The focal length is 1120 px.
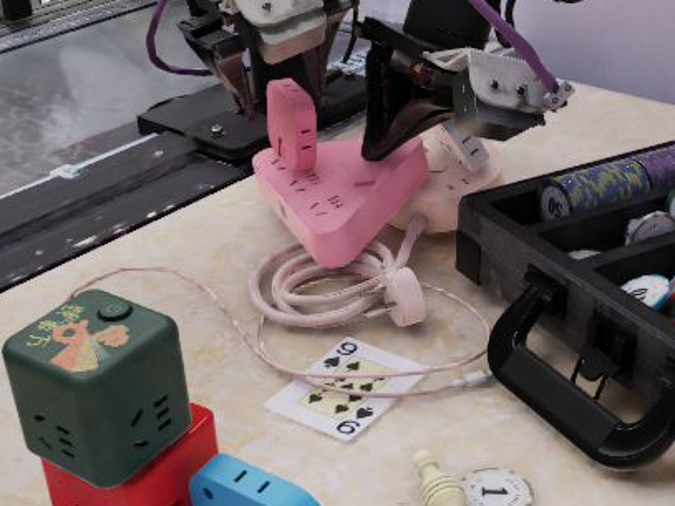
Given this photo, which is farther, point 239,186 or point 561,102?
point 239,186

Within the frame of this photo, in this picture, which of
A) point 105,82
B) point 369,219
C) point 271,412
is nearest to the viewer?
point 271,412

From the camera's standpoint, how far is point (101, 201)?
0.916 meters

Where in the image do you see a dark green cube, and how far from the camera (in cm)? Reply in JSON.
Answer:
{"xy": [72, 369], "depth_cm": 44.3}

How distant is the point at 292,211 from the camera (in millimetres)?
794

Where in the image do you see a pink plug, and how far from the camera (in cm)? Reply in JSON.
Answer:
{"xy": [286, 118], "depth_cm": 82.5}

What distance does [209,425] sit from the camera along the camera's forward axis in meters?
0.507

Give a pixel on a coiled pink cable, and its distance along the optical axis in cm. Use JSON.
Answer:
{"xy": [395, 291], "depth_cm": 70.9}

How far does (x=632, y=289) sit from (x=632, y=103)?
429mm

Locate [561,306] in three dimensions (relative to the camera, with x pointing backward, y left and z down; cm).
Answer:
(-66.4, -13.3, 3.2)

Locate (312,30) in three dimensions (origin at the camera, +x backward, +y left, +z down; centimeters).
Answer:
(-66.8, 1.5, -13.2)

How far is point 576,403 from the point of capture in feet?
2.015

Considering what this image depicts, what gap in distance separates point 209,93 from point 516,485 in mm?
613

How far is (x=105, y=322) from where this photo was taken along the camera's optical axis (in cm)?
47.1

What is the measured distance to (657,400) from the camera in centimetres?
58.3

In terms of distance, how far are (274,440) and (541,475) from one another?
150 mm

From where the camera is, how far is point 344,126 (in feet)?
3.414

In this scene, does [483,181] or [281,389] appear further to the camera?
[483,181]

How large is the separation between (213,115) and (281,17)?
38.0cm

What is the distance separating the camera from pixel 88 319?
1.555ft

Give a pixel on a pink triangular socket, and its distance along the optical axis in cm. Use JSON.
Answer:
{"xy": [327, 203], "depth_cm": 78.9}

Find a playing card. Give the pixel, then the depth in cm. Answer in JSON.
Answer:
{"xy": [345, 417], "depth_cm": 64.4}
